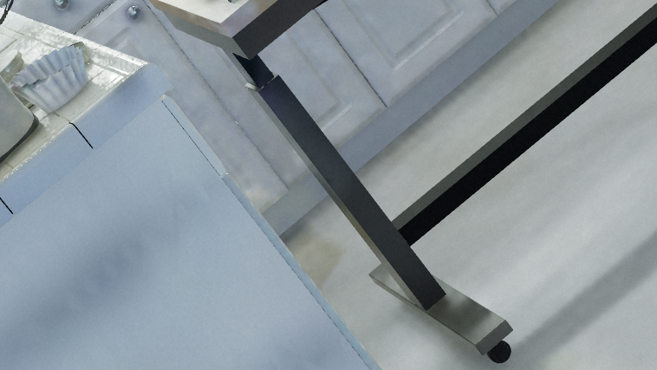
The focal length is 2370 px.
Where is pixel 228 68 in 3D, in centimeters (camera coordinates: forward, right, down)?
(543.6, -23.0, -26.7)

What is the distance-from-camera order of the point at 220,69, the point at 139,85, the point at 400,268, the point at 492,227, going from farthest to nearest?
the point at 220,69 → the point at 492,227 → the point at 400,268 → the point at 139,85

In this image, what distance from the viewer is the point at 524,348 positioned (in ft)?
13.94

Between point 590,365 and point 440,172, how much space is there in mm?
1310

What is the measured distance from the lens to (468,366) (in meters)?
4.33

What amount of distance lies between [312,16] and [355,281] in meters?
0.74

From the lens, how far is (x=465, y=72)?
571.4 centimetres

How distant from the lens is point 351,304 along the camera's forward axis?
4.96m

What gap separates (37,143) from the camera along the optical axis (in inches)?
142.84

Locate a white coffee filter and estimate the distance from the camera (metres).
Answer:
(48, 83), 3.704 metres

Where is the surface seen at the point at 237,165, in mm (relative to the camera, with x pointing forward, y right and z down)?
(5471, -209, -46)

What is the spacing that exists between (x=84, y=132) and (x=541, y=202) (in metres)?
1.44

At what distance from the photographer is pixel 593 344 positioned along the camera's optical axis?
161.02 inches

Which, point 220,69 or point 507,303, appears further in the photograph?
point 220,69

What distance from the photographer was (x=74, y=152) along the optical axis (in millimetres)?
3576

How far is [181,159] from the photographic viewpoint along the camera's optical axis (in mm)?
3649

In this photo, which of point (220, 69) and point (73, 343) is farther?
point (220, 69)

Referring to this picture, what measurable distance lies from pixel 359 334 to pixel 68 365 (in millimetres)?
1246
